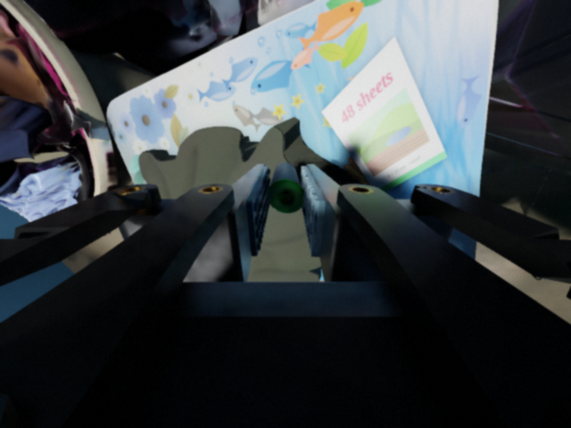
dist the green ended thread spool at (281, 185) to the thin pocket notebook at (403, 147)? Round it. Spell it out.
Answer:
twenty-two centimetres
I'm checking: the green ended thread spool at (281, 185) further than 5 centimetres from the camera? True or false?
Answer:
true
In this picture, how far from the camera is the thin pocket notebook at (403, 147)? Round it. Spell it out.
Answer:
twenty-four centimetres
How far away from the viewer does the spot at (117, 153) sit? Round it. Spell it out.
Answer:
forty centimetres
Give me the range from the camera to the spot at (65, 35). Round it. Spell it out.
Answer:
thirty-two centimetres
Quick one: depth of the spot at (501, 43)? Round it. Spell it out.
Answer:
twenty-four centimetres
